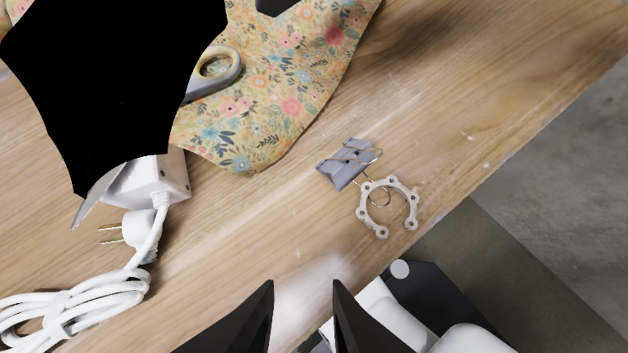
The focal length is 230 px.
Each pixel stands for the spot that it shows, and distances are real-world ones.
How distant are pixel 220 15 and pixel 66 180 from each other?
340mm

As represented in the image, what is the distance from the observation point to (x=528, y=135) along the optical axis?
0.238 meters

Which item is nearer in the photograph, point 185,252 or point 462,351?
point 185,252

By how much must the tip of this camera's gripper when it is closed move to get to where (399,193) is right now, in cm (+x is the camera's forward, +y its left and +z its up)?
(10.8, -8.7, 4.0)

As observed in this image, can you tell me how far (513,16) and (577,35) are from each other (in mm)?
74

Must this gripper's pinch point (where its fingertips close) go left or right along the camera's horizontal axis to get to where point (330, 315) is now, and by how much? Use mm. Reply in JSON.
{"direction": "right", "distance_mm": 19}

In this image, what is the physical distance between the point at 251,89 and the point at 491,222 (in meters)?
1.227

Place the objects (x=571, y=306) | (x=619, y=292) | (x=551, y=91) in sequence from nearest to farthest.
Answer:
(x=551, y=91), (x=619, y=292), (x=571, y=306)

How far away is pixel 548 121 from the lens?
24.3 cm

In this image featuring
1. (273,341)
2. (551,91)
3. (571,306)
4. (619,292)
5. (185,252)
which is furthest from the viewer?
(571,306)

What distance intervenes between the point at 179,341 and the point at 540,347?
4.237 feet

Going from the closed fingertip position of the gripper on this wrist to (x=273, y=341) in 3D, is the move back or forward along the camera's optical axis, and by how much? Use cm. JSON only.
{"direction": "forward", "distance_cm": 6.9}

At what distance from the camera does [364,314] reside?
7.7 cm

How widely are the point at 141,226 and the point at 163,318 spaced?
0.078 m

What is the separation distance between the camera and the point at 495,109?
251mm

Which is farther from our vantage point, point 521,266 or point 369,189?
point 521,266

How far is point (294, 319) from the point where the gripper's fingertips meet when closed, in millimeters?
96

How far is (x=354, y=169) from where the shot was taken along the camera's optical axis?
22.2 cm

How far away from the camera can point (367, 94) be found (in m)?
0.265

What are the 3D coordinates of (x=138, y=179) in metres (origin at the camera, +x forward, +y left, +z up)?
(0.182, 0.138, -0.002)

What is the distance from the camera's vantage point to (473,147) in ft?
0.774

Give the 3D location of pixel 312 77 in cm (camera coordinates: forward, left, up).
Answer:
(25.7, 0.1, 11.0)

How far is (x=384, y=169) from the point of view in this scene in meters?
0.231

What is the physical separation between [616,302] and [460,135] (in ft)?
3.888

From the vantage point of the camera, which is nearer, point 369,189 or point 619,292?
point 369,189

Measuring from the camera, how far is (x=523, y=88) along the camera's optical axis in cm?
25.9

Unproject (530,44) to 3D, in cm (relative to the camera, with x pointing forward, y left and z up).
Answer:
(28.1, -26.2, 16.0)
